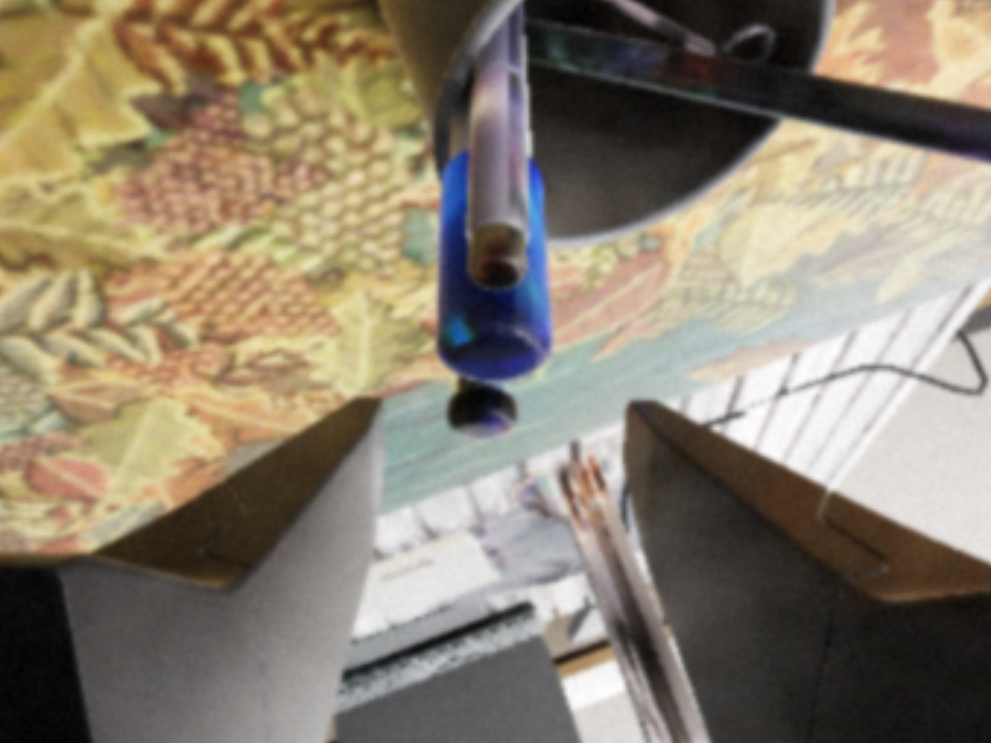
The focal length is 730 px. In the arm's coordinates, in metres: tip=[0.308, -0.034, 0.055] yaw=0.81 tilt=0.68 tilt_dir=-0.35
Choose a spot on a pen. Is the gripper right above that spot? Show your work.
Pen: pixel (498, 124)
Going straight down, the gripper lands at: (481, 376)
Offset right in the image ≈ 0.011 m
Offset up in the image ≈ 0.027 m
Image right, in the arm's axes = (cos(yaw), sin(yaw)) = (cos(0.81), sin(0.81)) = (0.689, 0.724)
Image up, in the arm's axes = (-sin(yaw), cos(yaw)) = (-0.724, 0.689)
Move = offset right * image right + offset up * image up = 0.011 * (0.689, 0.724) + 0.027 * (-0.724, 0.689) = (-0.012, 0.027) m
New position = tip + move = (0.308, -0.034) + (-0.012, 0.027) = (0.296, -0.007) m
Length of the move = sqrt((-0.012)^2 + 0.027^2) = 0.030 m
Lined up (within 0.02 m)? 0.030 >= 0.02, so no
